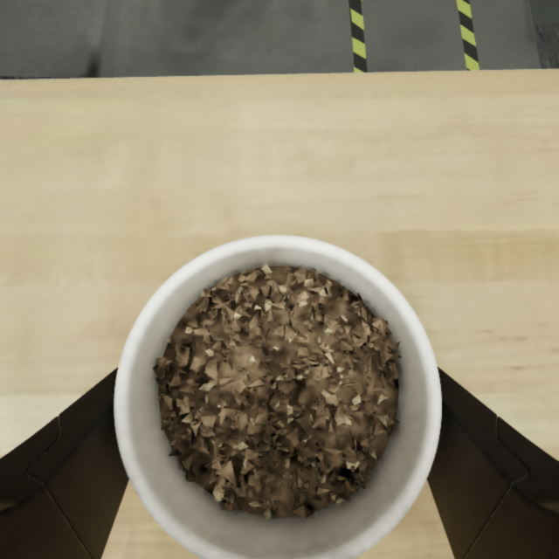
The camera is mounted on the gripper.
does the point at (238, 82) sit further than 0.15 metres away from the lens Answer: Yes
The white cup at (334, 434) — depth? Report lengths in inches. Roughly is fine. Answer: 4 inches
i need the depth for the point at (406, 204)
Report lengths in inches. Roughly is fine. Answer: 7 inches
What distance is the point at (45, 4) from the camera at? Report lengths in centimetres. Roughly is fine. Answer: 141 centimetres
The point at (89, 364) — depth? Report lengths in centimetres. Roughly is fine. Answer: 16 centimetres
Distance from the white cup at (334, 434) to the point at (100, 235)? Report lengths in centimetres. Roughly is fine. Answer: 15 centimetres
